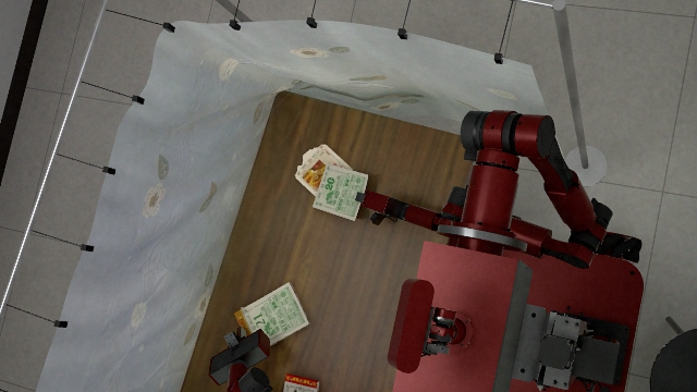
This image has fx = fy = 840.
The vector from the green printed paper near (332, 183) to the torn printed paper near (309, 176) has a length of 0.08 m.
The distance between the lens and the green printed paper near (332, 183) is 2.27 m.
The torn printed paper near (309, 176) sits 2.32 m from the camera.
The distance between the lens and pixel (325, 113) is 2.34 m.
